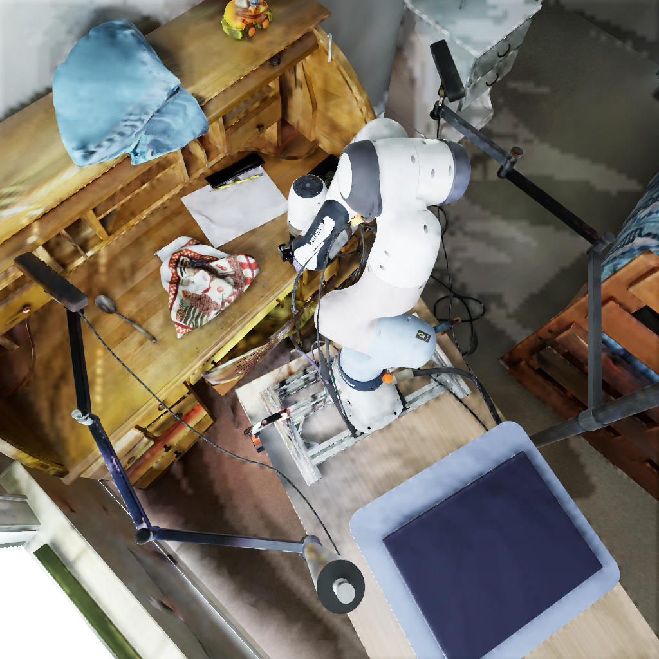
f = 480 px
Query: Camera-wise, the orange toy car at (248, 14) or the point at (189, 614), which is closer?
Result: The orange toy car at (248, 14).
Query: Work out how far the chair at (237, 369) is from the camera's viewpoint. No need to be exact.
Result: Approx. 141 centimetres.
Query: For this image, determine the depth of the light blue cloth at (97, 107). No need to be exact.
Result: Approx. 100 centimetres.
Query: I'd like the distance from the camera to the point at (582, 331). No need to be exact.
Result: Approx. 167 centimetres.
Query: In terms of depth, which comes first from the camera: the dark rectangular panel at (511, 566) or the white paper sheet at (237, 216)?
Result: The dark rectangular panel.
